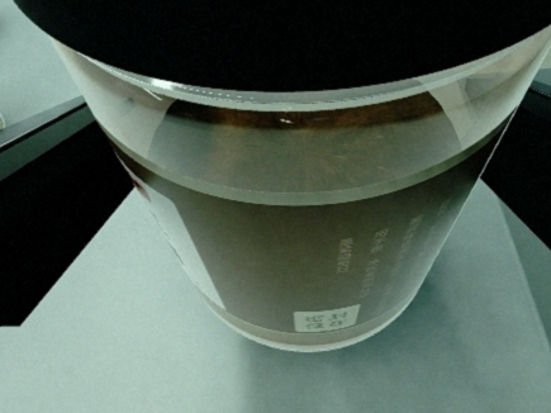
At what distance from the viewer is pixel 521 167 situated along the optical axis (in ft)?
0.292

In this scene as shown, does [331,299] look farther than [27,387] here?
No

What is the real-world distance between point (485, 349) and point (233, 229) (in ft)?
0.412

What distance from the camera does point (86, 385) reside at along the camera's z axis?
16.1 cm

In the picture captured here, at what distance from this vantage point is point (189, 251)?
0.298 feet

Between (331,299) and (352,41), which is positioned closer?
(352,41)

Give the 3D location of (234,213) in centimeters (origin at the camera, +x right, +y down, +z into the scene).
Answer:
(-0.6, 0.1, 6.6)

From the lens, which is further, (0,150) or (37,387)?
(37,387)

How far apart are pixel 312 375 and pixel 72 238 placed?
0.105 m

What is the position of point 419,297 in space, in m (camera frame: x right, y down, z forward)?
(0.055, 0.034, 0.167)

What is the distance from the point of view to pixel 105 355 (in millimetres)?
166

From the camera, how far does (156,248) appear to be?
0.616ft

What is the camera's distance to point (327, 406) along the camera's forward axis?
5.90 inches

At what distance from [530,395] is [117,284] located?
0.156m

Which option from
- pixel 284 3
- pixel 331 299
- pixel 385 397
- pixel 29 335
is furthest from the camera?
pixel 29 335

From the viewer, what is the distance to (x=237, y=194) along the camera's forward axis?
0.061 meters

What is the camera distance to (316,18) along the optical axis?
0.035 metres

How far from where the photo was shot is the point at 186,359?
0.162 m

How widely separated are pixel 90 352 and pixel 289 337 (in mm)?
90

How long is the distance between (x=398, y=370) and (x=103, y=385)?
0.345 ft

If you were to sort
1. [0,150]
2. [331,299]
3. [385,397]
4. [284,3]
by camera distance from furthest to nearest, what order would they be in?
[385,397] > [331,299] > [0,150] > [284,3]

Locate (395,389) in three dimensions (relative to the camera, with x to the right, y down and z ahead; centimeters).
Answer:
(4.1, 6.3, 15.1)

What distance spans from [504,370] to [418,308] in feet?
0.111
